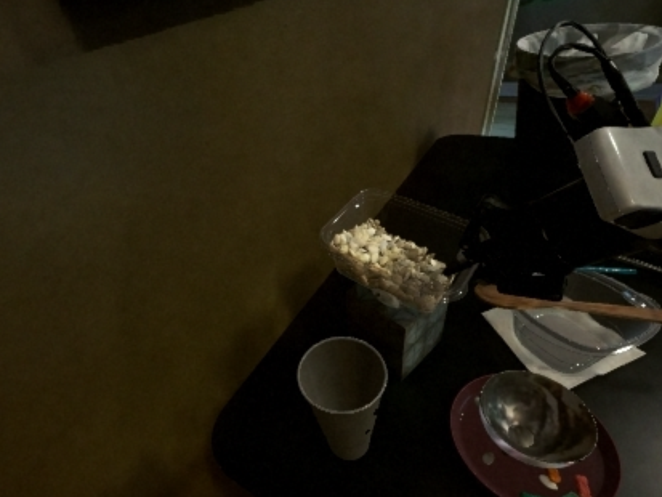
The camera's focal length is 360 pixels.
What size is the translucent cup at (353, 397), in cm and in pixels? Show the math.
True span ≈ 12.9 cm
Opposite edges: (324, 340), (371, 432)
Span in the image = √((371 - 324)² + (432 - 340)²) = 103 px
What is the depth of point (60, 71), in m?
0.276
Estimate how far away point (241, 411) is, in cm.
58.3
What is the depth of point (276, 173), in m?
0.532
